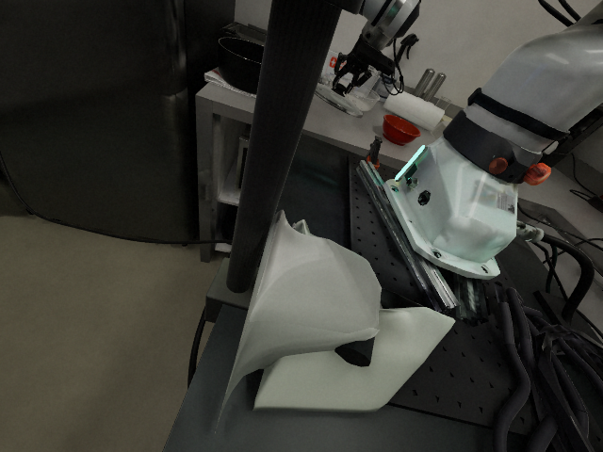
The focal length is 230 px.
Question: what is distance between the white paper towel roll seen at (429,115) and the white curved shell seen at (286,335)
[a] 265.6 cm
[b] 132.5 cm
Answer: b

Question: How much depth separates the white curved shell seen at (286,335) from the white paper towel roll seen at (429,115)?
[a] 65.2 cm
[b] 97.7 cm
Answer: b

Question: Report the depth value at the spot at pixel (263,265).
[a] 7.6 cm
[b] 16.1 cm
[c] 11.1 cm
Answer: b

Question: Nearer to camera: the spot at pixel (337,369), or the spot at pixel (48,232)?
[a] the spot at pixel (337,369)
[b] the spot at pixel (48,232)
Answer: a

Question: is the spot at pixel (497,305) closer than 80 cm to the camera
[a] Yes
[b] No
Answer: a

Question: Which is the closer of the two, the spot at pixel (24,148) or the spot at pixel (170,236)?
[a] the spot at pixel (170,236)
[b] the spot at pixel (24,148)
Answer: b

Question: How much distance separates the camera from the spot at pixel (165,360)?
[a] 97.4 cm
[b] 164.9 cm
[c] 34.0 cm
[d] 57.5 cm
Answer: a

